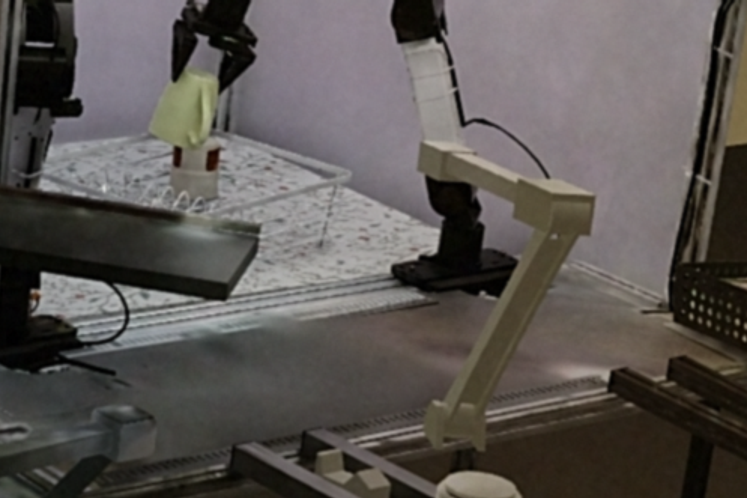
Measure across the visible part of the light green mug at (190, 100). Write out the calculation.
Actual span ≈ 11.7 cm
Edges: (173, 144), (203, 70)
Apparent span = √((203 - 173)² + (144 - 70)²) = 80 px
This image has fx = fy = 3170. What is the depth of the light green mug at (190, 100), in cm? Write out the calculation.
Distance from the camera = focal length · actual span / apparent span = 3170 · 11.7 / 80 = 463.6 cm
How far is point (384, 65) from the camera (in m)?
4.93
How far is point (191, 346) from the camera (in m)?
4.14
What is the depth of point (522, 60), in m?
4.68
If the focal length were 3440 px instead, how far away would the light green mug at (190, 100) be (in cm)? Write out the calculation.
Distance from the camera = focal length · actual span / apparent span = 3440 · 11.7 / 80 = 503.1 cm
